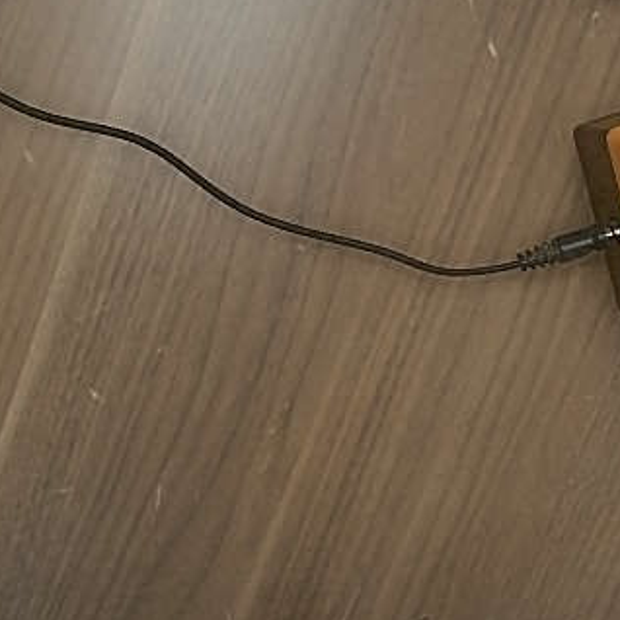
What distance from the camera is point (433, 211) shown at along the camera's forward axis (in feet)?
1.014

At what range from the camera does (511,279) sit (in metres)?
0.317

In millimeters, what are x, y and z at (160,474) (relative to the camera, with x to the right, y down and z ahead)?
(-57, 61, 330)

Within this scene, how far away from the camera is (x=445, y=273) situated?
30.0cm

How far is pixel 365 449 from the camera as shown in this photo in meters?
0.331

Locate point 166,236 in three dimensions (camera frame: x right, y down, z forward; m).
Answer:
(-0.051, -0.027, 0.307)

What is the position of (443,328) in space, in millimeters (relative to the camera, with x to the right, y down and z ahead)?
(48, 6, 320)

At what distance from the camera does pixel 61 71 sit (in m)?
0.291

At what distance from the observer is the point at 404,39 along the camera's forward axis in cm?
29.4

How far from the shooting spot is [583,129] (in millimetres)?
294

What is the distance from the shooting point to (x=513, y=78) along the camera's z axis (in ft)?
0.980

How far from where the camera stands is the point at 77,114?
29.5cm
